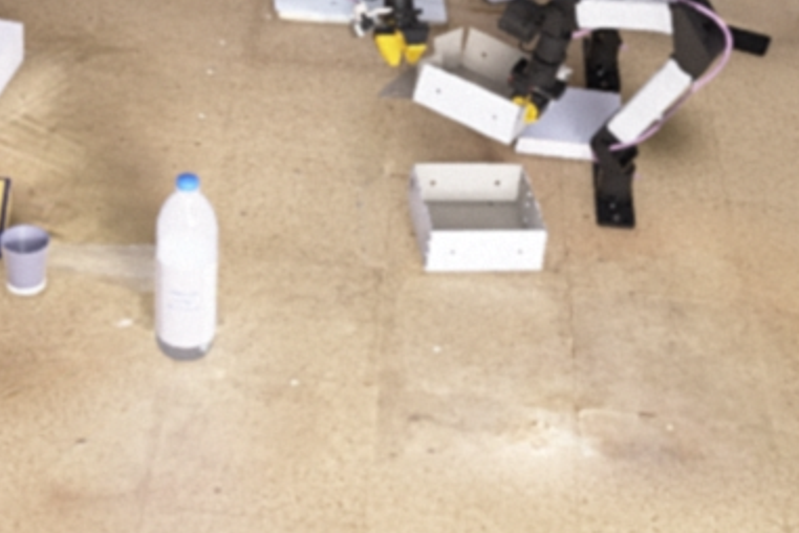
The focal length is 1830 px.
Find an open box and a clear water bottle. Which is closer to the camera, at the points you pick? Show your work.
Open box: pixel (504, 236), depth: about 304.0 cm
Clear water bottle: pixel (181, 229), depth: about 264.1 cm
Compare the depths: 264.1 < 304.0
Closer: clear water bottle
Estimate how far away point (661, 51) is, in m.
3.77
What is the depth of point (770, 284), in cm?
313.6
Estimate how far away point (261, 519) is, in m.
2.54
